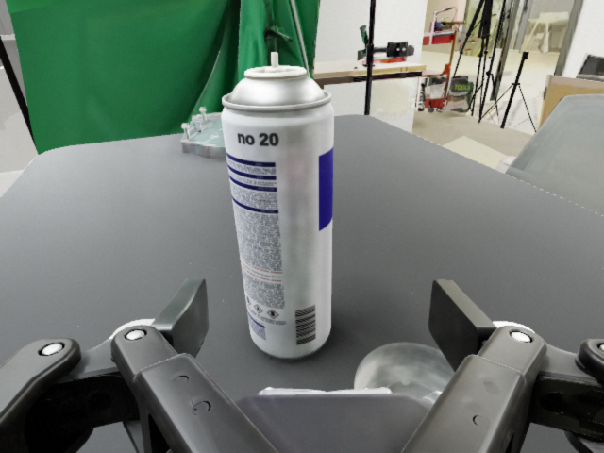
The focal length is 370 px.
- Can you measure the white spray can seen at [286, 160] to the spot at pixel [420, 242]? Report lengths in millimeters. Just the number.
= 242
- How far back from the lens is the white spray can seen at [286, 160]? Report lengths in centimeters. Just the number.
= 18.0
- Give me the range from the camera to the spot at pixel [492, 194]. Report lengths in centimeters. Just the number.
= 47.1
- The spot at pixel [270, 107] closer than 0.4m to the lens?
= Yep.
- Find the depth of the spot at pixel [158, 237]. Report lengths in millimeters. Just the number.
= 402
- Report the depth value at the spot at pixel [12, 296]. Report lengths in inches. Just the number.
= 12.6
